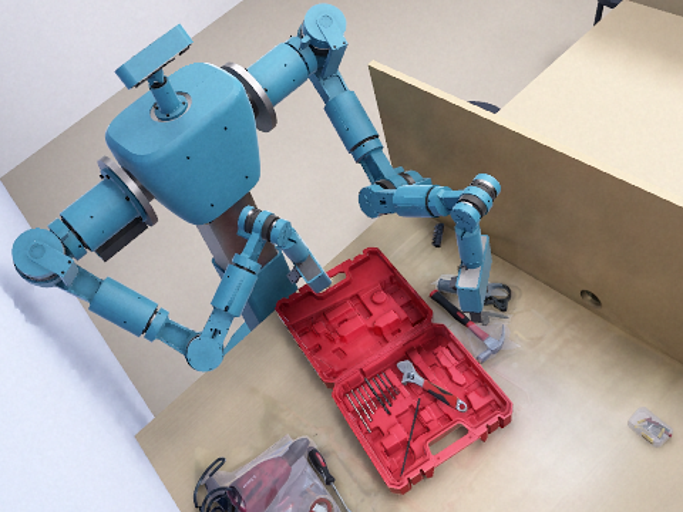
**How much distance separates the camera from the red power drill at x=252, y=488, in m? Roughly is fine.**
1.6

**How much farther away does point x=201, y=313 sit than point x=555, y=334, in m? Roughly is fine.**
1.2

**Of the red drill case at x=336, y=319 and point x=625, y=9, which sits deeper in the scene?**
point x=625, y=9

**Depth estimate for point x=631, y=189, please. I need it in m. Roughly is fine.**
1.4

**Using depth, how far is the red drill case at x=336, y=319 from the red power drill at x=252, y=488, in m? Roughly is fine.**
0.4

